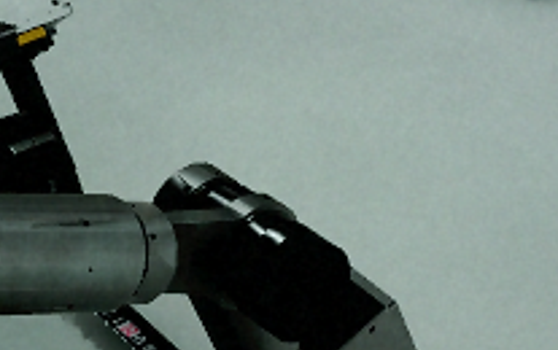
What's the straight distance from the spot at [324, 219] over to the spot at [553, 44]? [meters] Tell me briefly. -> ~0.27m
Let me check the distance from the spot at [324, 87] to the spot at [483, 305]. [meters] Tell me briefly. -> Just about 0.23m.
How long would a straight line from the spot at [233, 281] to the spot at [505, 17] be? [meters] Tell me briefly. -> Best guess: 0.76m.
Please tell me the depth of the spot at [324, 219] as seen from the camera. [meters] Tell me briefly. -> The depth is 1.76m.
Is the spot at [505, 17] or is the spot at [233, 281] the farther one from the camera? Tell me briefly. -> Farther: the spot at [505, 17]
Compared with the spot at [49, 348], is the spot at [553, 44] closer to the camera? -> no
